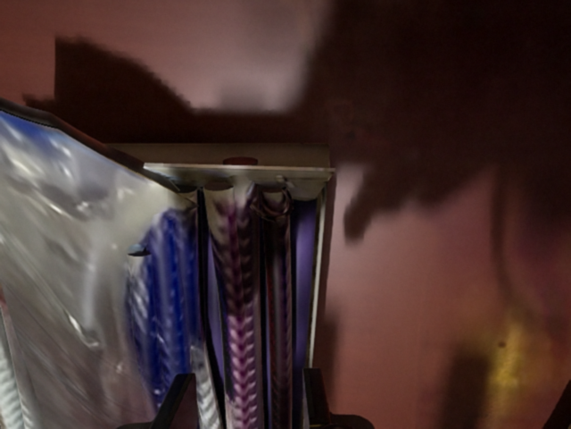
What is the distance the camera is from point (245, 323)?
0.657ft

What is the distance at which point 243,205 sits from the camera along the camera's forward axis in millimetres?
177

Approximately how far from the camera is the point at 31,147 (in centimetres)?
15.9

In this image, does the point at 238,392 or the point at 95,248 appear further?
the point at 238,392

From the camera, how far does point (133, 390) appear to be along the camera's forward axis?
211 millimetres

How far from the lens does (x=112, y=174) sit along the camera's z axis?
16.6 centimetres

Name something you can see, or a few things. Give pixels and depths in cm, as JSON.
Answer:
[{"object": "spiral coils", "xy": [236, 277], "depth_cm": 18.7}]

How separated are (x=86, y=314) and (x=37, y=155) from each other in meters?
0.074

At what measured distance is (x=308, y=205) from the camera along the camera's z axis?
19.5 cm

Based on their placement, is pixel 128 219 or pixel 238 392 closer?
pixel 128 219

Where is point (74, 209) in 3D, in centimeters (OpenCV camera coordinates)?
(-8.8, -0.2, 17.2)

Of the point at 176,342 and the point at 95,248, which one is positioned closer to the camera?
the point at 95,248

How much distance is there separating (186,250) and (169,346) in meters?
0.053

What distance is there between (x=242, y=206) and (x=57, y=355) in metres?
0.123

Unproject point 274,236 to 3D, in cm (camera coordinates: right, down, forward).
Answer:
(-0.5, 1.0, 18.2)

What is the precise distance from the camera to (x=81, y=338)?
0.634 ft

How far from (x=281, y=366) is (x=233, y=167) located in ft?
0.355

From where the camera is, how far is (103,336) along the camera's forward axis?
0.636ft
